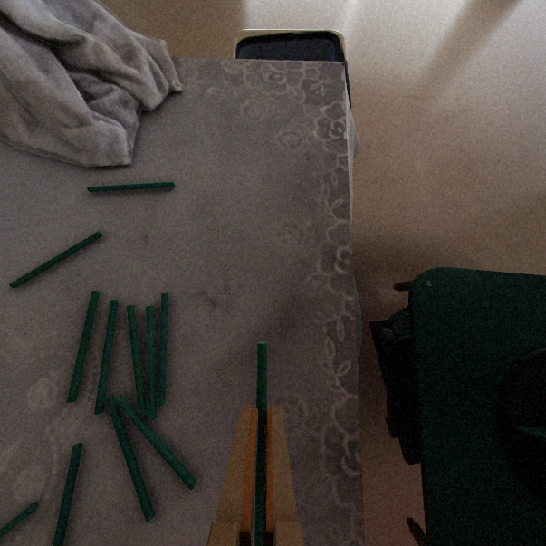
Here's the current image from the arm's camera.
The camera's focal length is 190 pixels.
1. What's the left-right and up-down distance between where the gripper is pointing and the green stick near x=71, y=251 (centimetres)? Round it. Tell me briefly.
Move the gripper 16 cm to the left and 6 cm up.
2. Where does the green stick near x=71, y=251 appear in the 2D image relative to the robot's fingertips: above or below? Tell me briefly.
In the 2D image, the green stick near x=71, y=251 is above the robot's fingertips.
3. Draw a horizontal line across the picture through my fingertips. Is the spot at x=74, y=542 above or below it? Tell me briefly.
The spot at x=74, y=542 appears below the fingertips in the picture.
